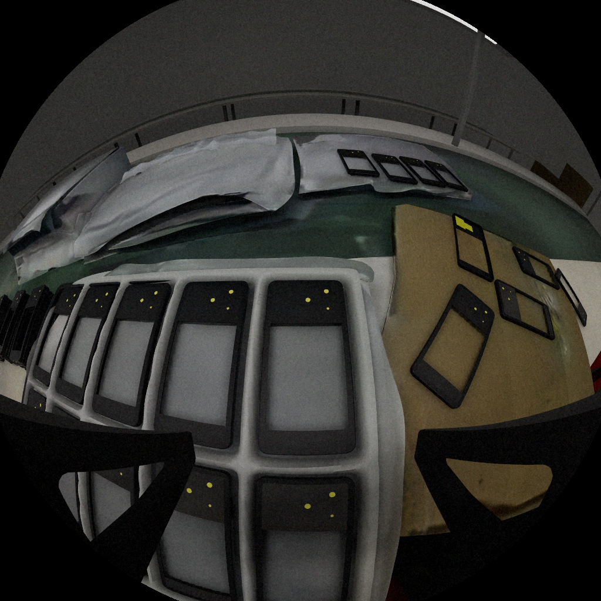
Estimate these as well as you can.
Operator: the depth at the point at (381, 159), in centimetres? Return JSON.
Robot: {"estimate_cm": 48.0}
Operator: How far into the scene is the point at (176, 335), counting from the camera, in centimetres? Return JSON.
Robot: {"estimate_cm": 20.1}
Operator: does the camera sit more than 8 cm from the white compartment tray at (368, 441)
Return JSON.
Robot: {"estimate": true}
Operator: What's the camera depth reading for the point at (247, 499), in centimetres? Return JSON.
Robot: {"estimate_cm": 11.7}
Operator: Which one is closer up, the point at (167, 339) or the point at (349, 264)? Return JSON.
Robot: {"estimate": "point at (167, 339)"}
